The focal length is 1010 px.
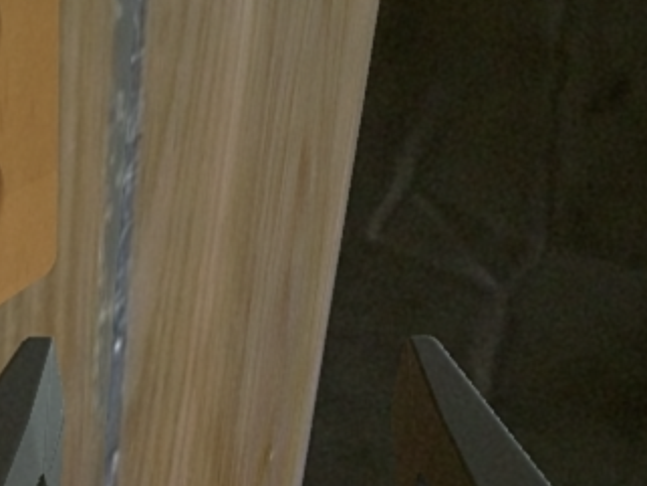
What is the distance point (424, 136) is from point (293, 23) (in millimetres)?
163

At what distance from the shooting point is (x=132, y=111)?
0.971ft

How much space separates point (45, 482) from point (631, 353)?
0.504 metres

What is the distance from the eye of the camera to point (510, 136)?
544mm

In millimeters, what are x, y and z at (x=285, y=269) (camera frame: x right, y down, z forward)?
(-18, 12, 480)

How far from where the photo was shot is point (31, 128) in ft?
0.570

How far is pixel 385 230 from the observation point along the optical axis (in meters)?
0.581

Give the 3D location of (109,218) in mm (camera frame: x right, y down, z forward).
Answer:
(-64, -7, 298)

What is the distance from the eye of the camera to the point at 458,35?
0.533 m

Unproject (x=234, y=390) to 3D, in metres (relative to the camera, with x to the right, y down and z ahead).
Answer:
(-0.040, 0.066, 0.451)

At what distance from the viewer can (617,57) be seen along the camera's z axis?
0.517 metres

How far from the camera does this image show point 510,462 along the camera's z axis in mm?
93

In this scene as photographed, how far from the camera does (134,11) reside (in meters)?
0.283

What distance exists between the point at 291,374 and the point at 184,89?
0.242 meters

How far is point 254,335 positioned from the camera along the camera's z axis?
0.460 metres

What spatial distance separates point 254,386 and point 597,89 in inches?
8.88
